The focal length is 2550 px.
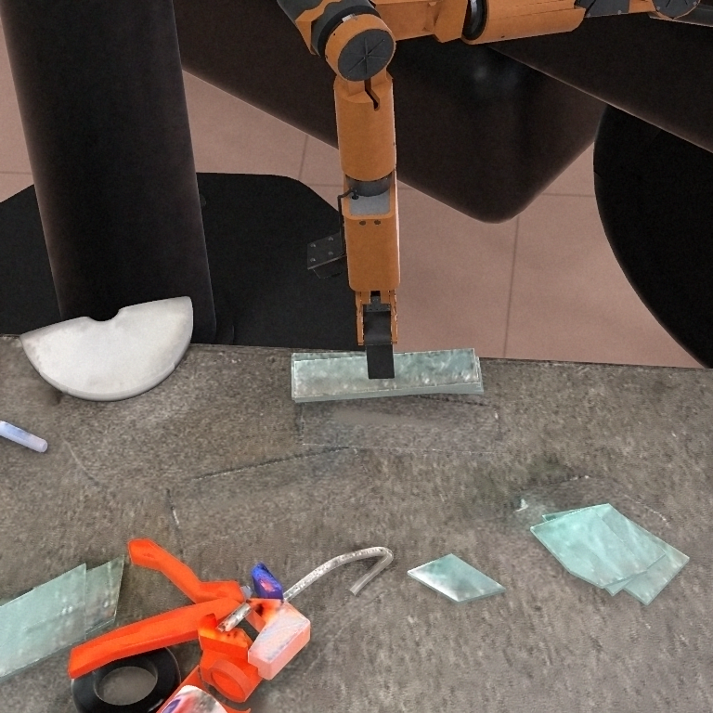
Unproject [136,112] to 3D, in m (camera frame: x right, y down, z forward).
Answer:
(-0.201, -0.223, 2.329)

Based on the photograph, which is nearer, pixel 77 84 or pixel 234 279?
pixel 77 84

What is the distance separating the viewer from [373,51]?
1.868 metres

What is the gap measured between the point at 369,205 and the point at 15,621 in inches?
16.66

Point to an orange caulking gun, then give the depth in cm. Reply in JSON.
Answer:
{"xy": [279, 631], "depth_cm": 192.8}

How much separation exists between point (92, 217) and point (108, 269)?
0.071m

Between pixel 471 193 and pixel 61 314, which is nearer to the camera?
pixel 61 314

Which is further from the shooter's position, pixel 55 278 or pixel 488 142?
pixel 488 142

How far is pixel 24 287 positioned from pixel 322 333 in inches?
12.94

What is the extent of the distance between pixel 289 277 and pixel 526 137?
0.376 m

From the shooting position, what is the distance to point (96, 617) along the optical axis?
1.982 metres

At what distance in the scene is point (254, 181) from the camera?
2.803 metres

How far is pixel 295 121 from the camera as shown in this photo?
3103 mm

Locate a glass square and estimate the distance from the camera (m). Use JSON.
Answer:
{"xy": [456, 571], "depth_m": 2.003}

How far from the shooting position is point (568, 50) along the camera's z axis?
2.735m

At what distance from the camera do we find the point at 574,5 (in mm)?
1978

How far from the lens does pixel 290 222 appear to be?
2757mm

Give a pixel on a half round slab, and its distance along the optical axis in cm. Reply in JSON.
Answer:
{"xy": [126, 339], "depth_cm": 217.6}

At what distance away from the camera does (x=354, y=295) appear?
267.9 centimetres

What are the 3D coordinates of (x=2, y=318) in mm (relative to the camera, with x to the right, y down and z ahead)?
(-373, -40, 2683)
